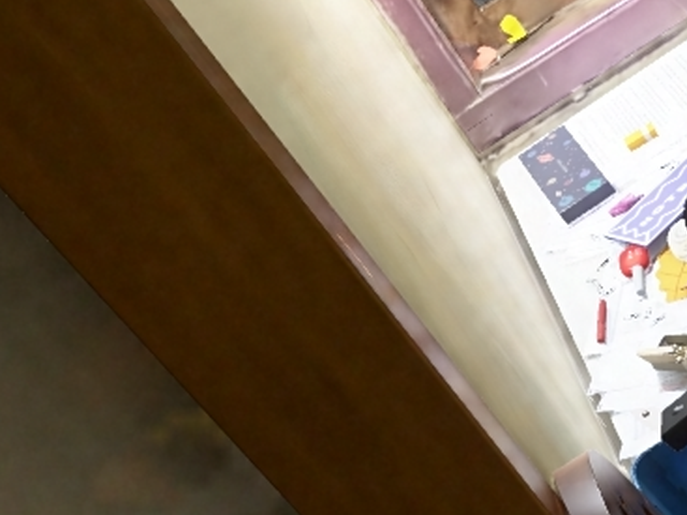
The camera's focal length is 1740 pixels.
The straight-line distance between the spot at (38, 264) and the dark patterned pencil case near (575, 190) is 2.4 feet.
The estimated distance from the spot at (626, 405) to the spot at (161, 397) is 1.5 feet.
The camera sees the spot at (626, 306) at a depth of 6.2 feet.
